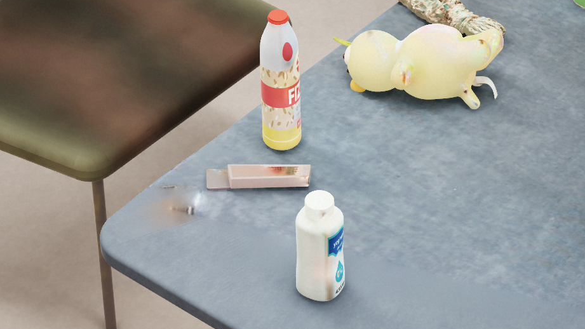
[INFO] the surface at (230, 162) ↔ the yellow plush toy at (455, 58) distance: 36 centimeters
[INFO] depth to the yellow plush toy at (455, 58): 297 centimeters
[INFO] point-to-point distance the surface at (232, 65)–the surface at (356, 127): 78 centimeters
[INFO] farther one between the surface at (118, 19) and the surface at (230, 162): the surface at (118, 19)
[INFO] distance from camera to the surface at (232, 65): 375 centimeters
[INFO] the surface at (427, 87) depth estimate: 300 centimeters
[INFO] the surface at (564, 43) depth from viewpoint: 315 centimeters
[INFO] measured depth of the surface at (131, 69): 373 centimeters
